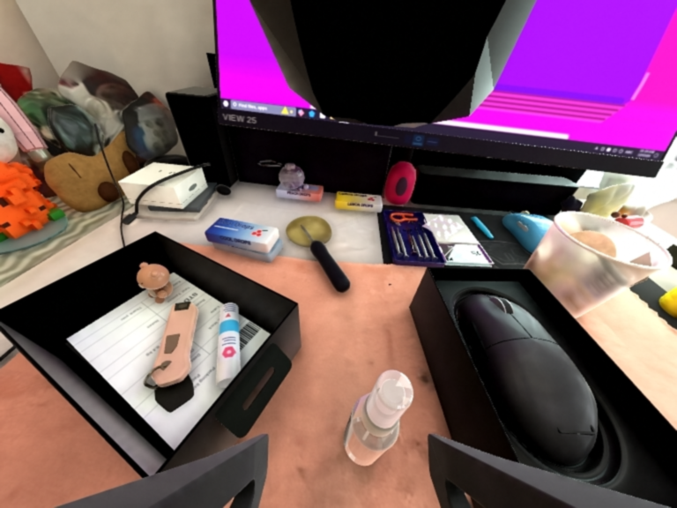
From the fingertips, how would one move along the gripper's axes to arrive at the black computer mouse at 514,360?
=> 11.8 cm to the right, 1.2 cm up, 7.1 cm forward
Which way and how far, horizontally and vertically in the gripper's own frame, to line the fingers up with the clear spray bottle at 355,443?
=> 0.7 cm to the right, 3.1 cm down
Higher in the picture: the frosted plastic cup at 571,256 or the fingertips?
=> the frosted plastic cup at 571,256
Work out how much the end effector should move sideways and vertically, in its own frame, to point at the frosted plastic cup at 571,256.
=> 23.1 cm to the right, 9.2 cm up
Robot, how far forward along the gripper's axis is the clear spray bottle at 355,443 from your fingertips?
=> 5.7 cm
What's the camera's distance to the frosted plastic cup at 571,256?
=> 23.7 cm
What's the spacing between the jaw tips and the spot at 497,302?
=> 18.2 cm
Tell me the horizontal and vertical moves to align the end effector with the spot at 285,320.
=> 4.3 cm to the left, 3.8 cm up
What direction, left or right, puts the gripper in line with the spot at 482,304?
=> right
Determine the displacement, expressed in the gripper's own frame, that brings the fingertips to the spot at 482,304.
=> 12.4 cm to the right, 4.7 cm up, 11.3 cm forward
